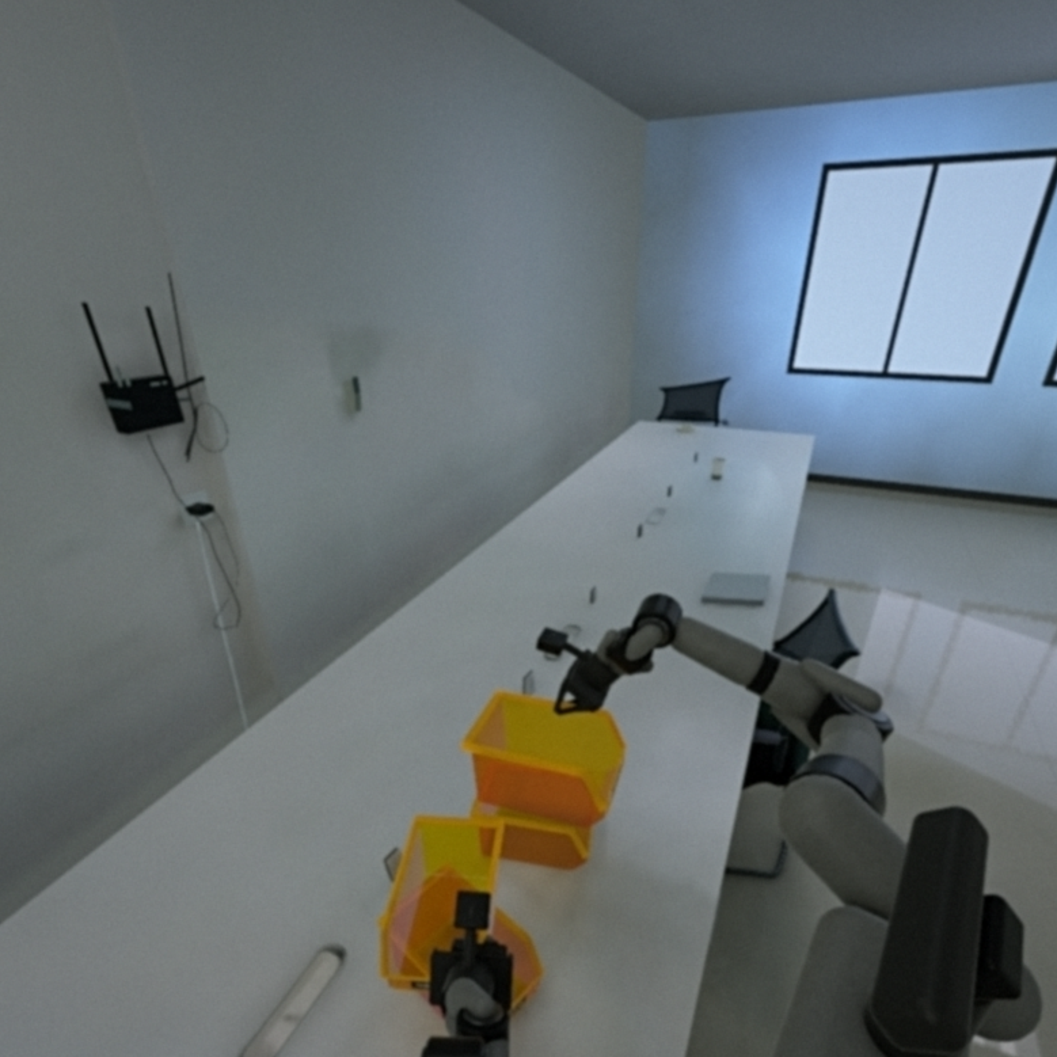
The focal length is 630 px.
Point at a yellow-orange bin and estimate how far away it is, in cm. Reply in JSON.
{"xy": [533, 744], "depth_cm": 110.7}
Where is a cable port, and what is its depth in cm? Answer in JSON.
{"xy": [262, 1044], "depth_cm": 96.9}
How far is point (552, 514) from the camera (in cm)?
294.2
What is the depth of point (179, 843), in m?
1.31
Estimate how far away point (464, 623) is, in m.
2.08
